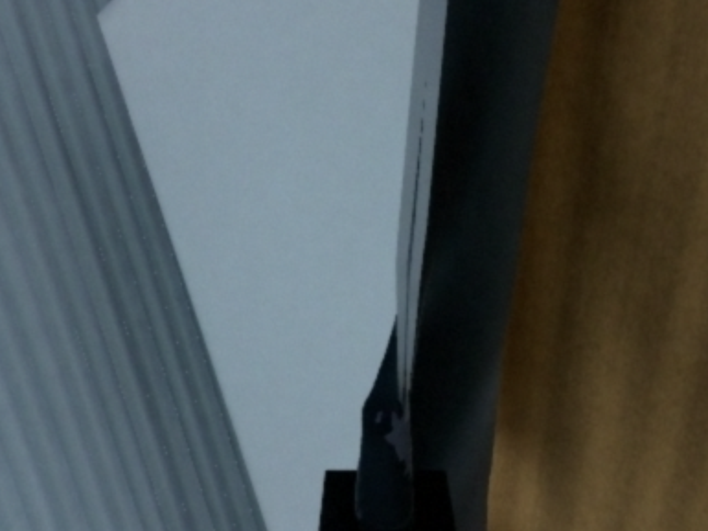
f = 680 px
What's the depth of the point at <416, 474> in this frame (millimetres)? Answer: About 123 millimetres.
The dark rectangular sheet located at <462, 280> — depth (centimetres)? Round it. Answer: About 13 centimetres.
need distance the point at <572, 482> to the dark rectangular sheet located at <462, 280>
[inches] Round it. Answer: About 7 inches.
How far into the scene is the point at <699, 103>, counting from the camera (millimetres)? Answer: About 177 millimetres.
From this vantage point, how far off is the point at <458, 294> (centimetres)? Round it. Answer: About 13 centimetres.
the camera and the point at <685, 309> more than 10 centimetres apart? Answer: Yes.
